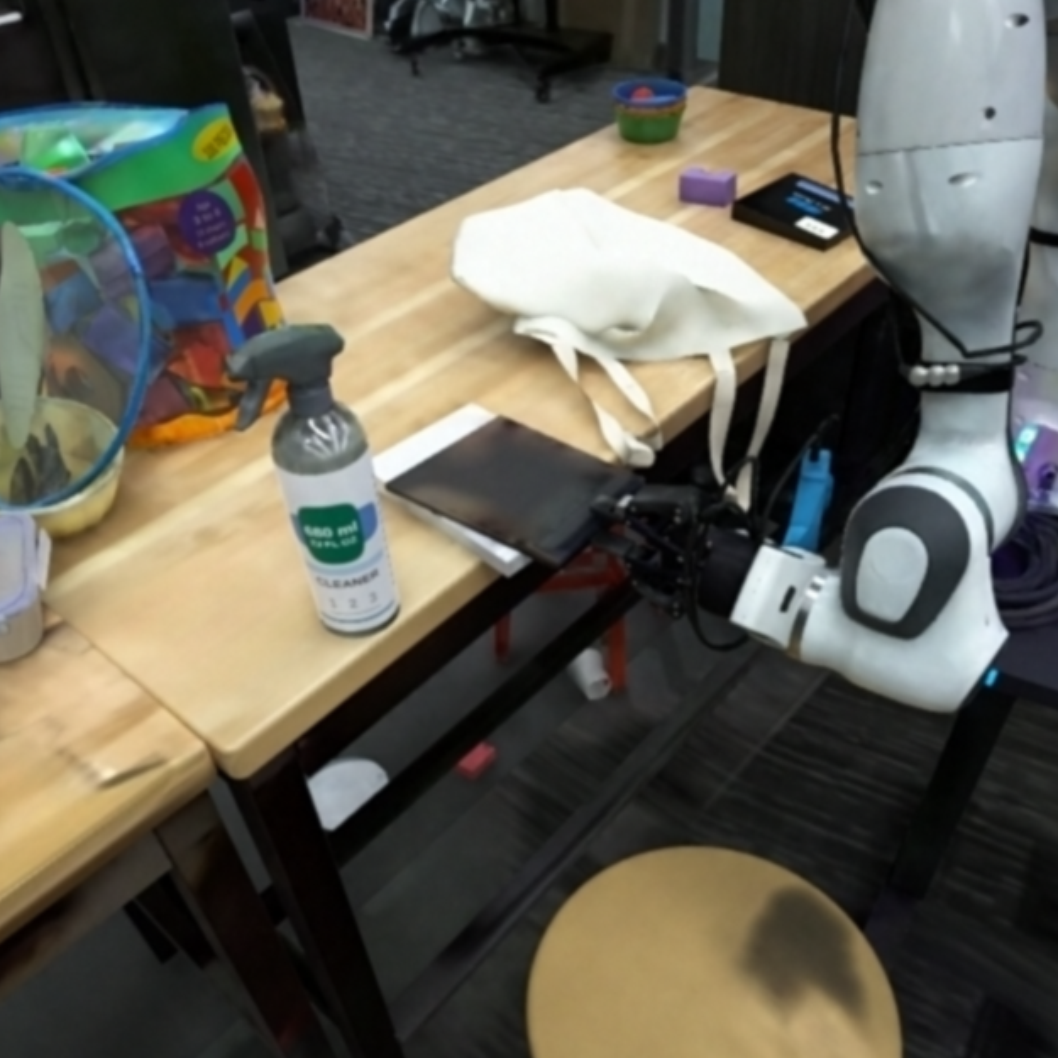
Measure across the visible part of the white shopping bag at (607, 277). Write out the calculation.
True size ≈ 39.9 cm
Endpoints: (457, 232), (790, 334)
Apparent size = √((790 - 457)² + (334 - 232)²) = 348 px
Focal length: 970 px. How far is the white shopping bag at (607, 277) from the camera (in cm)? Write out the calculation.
Distance from the camera = focal length × true size / apparent size = 970 × 39.9 / 348 = 111.2 cm
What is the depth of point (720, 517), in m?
1.96
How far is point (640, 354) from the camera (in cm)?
111.6
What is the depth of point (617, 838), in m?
1.83
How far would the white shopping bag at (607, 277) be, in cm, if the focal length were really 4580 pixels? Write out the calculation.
Distance from the camera = focal length × true size / apparent size = 4580 × 39.9 / 348 = 525.1 cm
